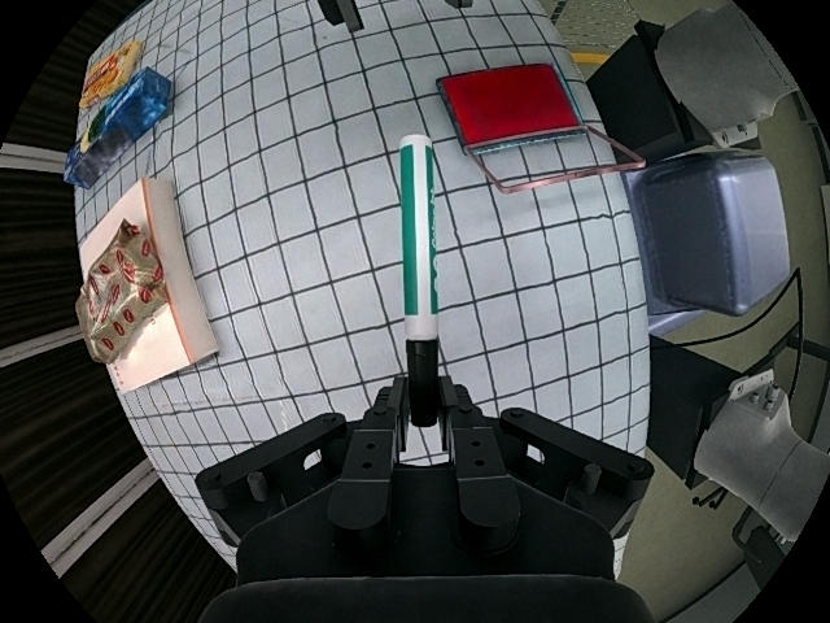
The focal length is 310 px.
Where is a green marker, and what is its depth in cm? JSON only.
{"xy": [422, 291], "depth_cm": 13.9}
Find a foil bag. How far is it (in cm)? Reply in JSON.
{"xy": [114, 310], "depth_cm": 19.2}
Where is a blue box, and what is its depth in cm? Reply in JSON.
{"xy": [129, 121], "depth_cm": 19.6}
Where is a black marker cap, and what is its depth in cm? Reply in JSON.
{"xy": [428, 351], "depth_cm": 14.0}
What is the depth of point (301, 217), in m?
0.25
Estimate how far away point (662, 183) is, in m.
0.31
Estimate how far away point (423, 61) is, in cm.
22.1
